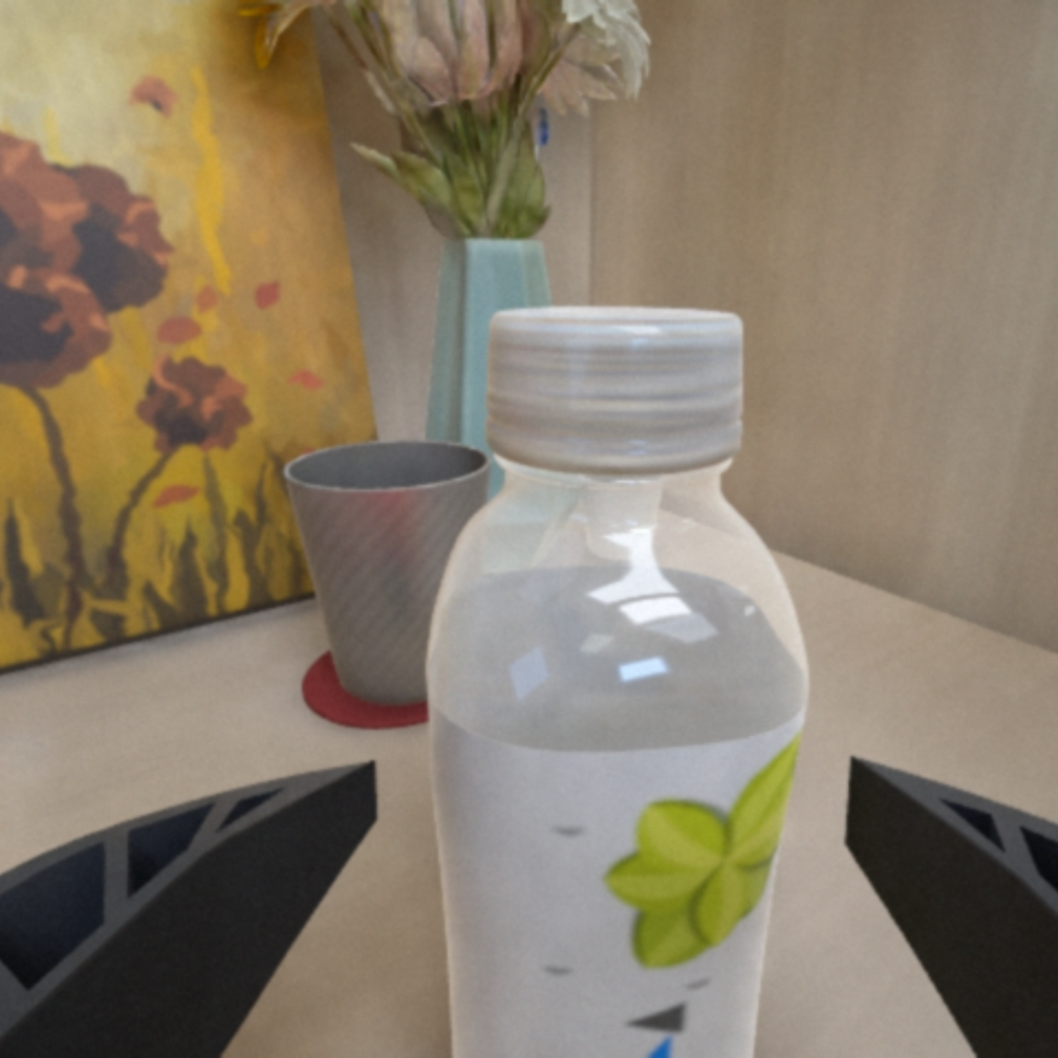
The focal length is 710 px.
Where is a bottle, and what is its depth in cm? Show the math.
Position in the image: (646, 878)
Endpoints: (430, 756), (797, 756)
Apparent span = 797 - 430 = 367 px
True span ≈ 5.6 cm
Distance = focal length · true span / apparent span = 710 · 5.6 / 367 = 10.8 cm
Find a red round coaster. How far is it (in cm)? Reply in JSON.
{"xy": [336, 702], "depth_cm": 32.3}
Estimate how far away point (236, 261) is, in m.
0.386
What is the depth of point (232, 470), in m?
0.394
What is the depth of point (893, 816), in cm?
10.4
